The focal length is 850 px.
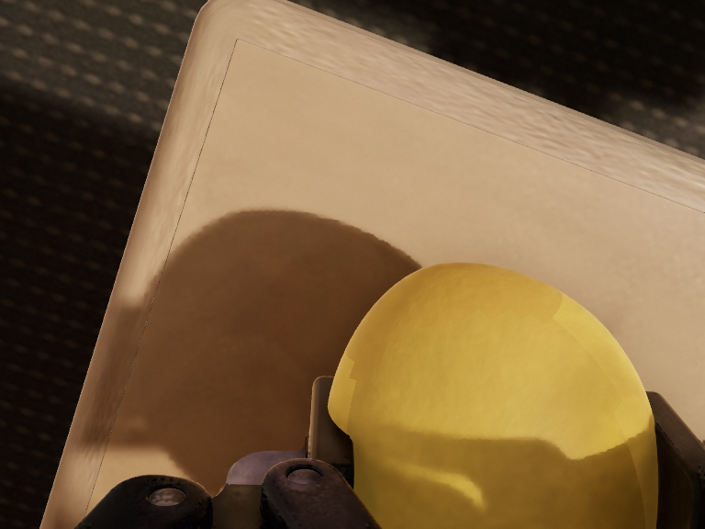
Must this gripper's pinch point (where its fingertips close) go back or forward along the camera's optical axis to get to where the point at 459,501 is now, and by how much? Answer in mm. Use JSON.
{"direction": "back", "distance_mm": 42}

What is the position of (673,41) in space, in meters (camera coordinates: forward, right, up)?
(0.921, 0.349, 0.242)

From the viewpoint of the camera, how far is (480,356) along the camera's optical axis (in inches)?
5.15

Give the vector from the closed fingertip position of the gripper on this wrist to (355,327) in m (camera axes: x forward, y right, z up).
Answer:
(0.023, -0.025, 0.017)

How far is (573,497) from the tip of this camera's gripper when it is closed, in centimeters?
4.1

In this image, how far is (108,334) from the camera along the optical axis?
0.192m

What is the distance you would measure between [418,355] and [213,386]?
0.077 meters

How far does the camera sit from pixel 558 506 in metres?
0.129

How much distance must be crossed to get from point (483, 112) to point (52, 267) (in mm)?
872

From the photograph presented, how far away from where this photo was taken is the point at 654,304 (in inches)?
7.60

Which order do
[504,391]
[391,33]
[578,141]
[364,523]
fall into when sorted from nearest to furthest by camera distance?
1. [364,523]
2. [504,391]
3. [578,141]
4. [391,33]

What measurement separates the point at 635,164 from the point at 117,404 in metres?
0.128

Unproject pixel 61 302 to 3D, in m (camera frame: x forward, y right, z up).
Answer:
(0.980, -0.337, -0.044)

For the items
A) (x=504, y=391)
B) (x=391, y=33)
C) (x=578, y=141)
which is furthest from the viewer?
(x=391, y=33)

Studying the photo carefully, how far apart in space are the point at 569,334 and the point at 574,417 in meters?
0.014

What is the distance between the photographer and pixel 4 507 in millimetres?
1048

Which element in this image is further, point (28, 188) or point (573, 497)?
point (28, 188)

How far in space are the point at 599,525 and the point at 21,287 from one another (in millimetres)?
941

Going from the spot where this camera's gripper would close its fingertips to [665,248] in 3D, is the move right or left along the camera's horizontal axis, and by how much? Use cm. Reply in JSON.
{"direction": "right", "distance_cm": 4.5}

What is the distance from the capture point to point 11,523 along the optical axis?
1.054m

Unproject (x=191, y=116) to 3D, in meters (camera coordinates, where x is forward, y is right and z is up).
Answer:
(0.179, -0.034, 0.031)

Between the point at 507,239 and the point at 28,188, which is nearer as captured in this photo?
the point at 507,239

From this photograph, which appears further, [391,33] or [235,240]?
[391,33]

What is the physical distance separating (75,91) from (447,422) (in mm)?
875

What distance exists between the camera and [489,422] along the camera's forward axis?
0.421ft

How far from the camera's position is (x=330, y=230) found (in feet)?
0.611

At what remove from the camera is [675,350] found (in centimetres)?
19.6
